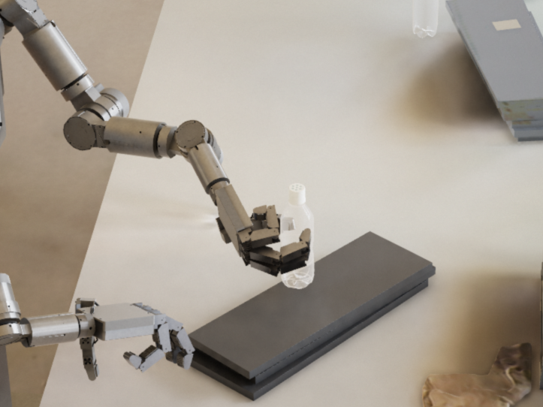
depth at the spot at pixel x=418, y=285 (centimeters) ... 397
proximity winner the clear bottle at pixel x=423, y=25 vs the crumpled brown rag at pixel x=460, y=394 ... crumpled brown rag
the dark grey panel at pixel x=312, y=314 observed depth (centimeters) ... 383
the spot at pixel x=471, y=46 distance from lens (centimeters) ... 463
camera-to-spot at pixel x=246, y=233 distance (centimeters) ... 375
depth reading for the spot at pixel x=317, y=263 (centimeters) ... 398
range to the spot at pixel x=307, y=242 (centimeters) ... 377
